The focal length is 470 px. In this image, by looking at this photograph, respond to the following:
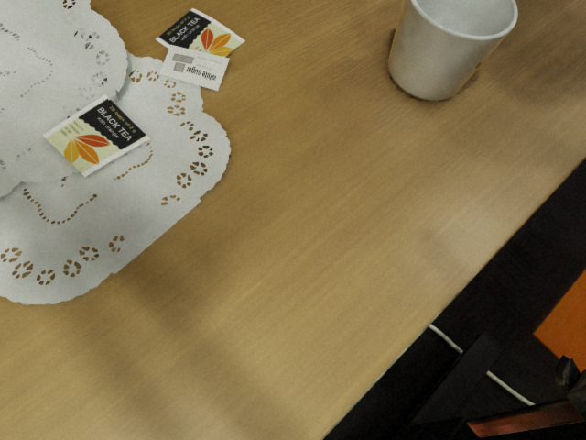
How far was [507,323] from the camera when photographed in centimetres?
116.7

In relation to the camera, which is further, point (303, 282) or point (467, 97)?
point (467, 97)

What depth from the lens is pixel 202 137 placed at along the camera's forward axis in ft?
1.297

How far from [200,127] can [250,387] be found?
0.213m

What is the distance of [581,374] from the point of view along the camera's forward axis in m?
0.271

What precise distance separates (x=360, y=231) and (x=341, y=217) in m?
0.019

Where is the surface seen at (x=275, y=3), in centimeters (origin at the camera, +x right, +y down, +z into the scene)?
(-1.8, -22.4, 48.9)

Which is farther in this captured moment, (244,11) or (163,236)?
(244,11)

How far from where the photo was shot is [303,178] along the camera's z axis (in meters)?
0.397

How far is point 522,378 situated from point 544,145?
84.6 centimetres

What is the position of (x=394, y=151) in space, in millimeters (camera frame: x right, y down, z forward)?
(91, -61, 424)

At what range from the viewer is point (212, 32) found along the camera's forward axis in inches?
17.81

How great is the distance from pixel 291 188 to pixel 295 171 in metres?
0.017

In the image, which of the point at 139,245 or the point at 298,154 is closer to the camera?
the point at 139,245

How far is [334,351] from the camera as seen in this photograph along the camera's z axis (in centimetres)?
33.5

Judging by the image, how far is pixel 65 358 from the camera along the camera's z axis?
308 mm

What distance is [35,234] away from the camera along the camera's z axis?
342 mm
